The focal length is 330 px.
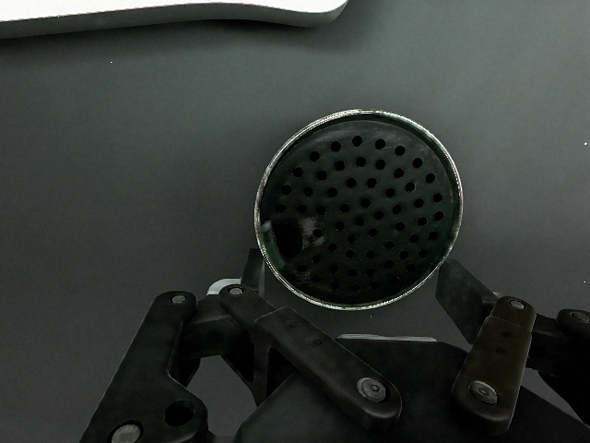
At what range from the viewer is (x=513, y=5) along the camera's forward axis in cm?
14.7

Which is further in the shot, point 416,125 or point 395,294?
point 395,294

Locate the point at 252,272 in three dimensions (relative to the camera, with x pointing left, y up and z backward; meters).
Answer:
(0.017, -0.021, -0.131)

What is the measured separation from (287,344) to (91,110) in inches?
5.68

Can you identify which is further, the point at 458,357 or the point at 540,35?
the point at 540,35

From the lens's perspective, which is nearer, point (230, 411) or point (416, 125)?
point (416, 125)

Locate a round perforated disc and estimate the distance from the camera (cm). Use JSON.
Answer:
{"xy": [399, 268], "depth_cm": 14.9}

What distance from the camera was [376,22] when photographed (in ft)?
0.483

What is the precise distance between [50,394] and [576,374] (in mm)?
274

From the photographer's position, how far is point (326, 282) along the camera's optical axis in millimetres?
149

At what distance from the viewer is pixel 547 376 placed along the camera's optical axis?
11.5 centimetres

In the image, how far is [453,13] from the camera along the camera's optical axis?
0.147 metres

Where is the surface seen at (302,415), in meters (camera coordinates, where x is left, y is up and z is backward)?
(-0.002, -0.042, -0.071)

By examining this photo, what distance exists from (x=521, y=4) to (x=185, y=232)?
194 mm

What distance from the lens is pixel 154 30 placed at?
5.69 inches

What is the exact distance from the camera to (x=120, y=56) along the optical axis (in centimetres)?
14.7

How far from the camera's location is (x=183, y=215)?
0.566 feet

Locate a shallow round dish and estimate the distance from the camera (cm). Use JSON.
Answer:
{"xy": [304, 133], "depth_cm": 12.6}

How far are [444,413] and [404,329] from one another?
135 mm
